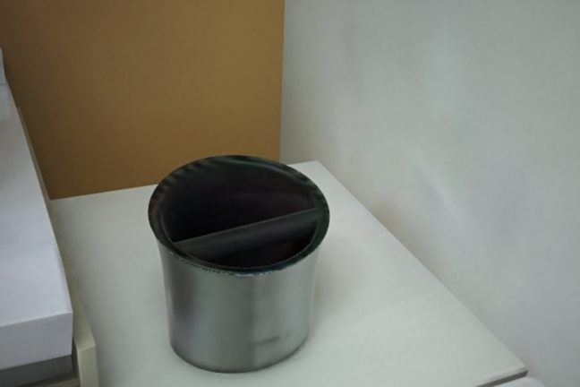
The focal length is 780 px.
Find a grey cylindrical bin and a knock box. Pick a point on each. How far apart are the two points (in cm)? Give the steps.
Grey cylindrical bin: pixel (222, 326), depth ~ 78.1 cm
Knock box: pixel (245, 237), depth ~ 78.2 cm
Difference in the image plane ~ 9.2 cm
Depth difference = 78.2 - 78.1 = 0.1 cm
Straight-line distance = sqrt(difference in the image plane**2 + depth difference**2) = sqrt(9.2**2 + 0.1**2) = 9.2 cm
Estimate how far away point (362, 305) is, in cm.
93.9
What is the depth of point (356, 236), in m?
1.085
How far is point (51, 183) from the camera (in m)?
1.278
